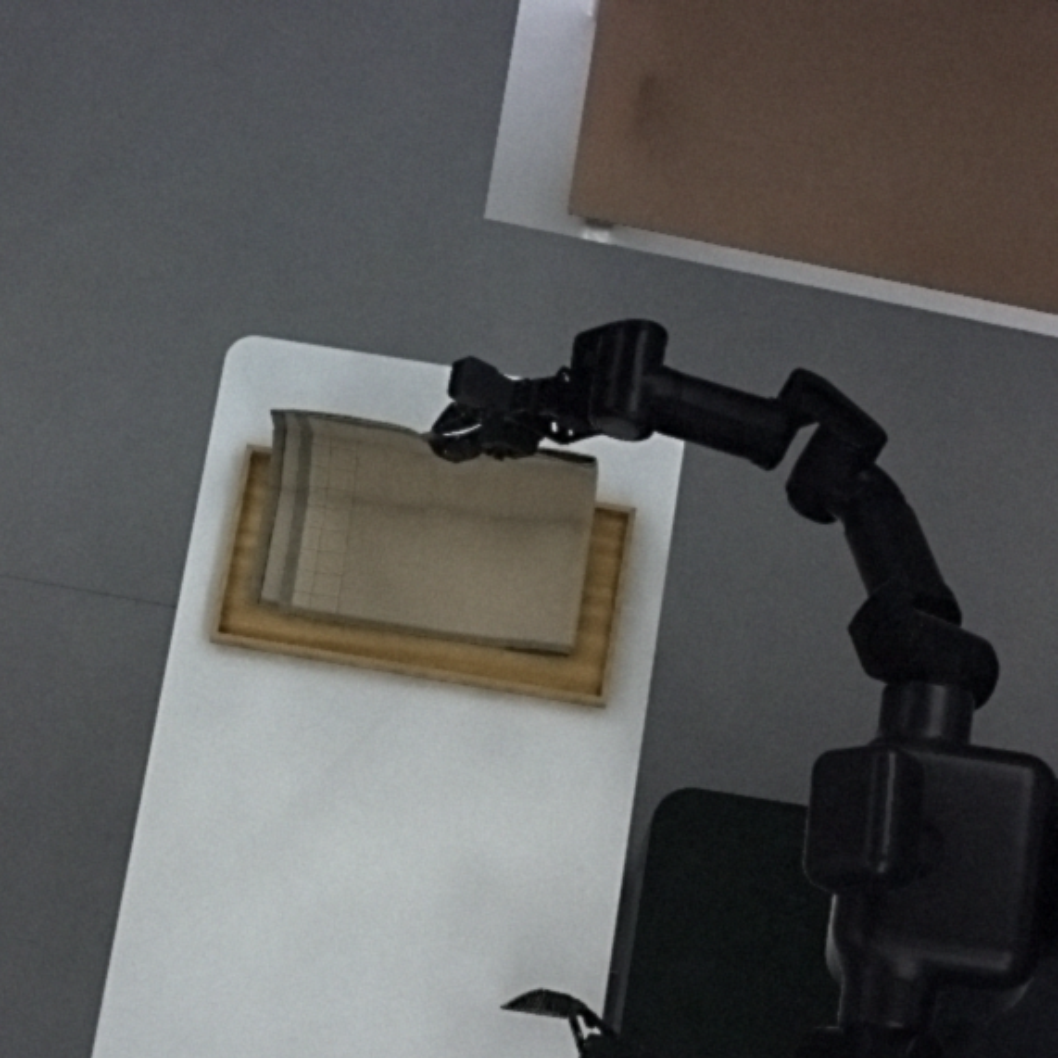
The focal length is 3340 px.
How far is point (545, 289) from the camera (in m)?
5.176
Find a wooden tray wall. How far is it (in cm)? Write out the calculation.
Position in the image: (317, 656)
Opposite edges: (213, 636), (604, 702)
Span in pixels = sqrt((604 - 213)^2 + (702 - 636)^2) = 397 px
Real span: about 49.3 cm
Distance = focal length * real span / span in pixels = 3340 * 49.3 / 397 = 414.8 cm
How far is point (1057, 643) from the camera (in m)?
4.993
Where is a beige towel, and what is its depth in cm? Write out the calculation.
Position in the image: (449, 527)
Opposite edges: (263, 506), (587, 558)
Span in pixels = sqrt((587 - 263)^2 + (558 - 506)^2) = 328 px
Real span: about 41.4 cm
Distance = focal length * real span / span in pixels = 3340 * 41.4 / 328 = 421.6 cm
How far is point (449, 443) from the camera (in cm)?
402.2
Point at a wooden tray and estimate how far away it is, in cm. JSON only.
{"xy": [606, 566], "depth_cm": 420.2}
